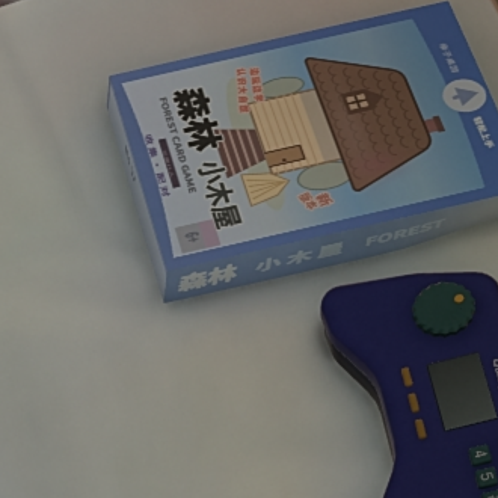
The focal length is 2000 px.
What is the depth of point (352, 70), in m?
1.047
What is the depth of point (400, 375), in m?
0.926
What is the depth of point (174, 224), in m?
1.004
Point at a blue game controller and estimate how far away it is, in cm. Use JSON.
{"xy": [448, 489], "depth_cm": 88.6}
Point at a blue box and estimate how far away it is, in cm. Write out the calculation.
Position in the image: (325, 136)
Edge pixels: (131, 190), (496, 108)
Size in the image = √((496 - 131)² + (190 - 108)²) = 374 px
Physical size ≈ 19.1 cm
Distance from the camera = focal length × physical size / size in the image = 2000 × 19.1 / 374 = 102.1 cm
